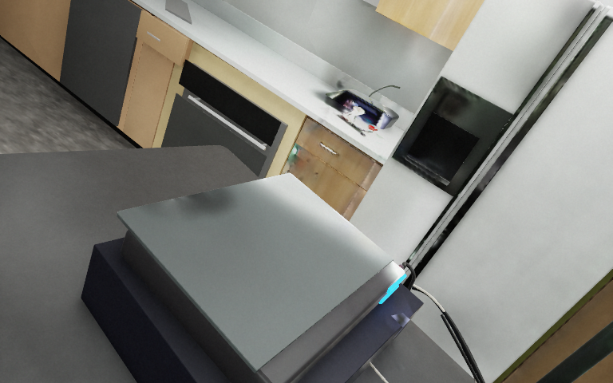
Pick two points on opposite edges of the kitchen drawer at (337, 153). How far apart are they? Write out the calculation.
Real size ≈ 14.0 cm
Endpoints: (330, 165), (345, 141)
Apparent size = √((345 - 330)² + (165 - 141)²) = 28 px
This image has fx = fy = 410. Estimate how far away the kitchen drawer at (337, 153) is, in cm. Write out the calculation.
Distance from the camera = focal length × real size / apparent size = 410 × 14.0 / 28 = 205.0 cm
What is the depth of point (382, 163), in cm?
179.6
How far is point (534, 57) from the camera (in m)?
1.33
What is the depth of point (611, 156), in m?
1.29
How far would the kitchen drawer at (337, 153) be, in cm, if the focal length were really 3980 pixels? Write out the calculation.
Distance from the camera = focal length × real size / apparent size = 3980 × 14.0 / 28 = 1990.0 cm
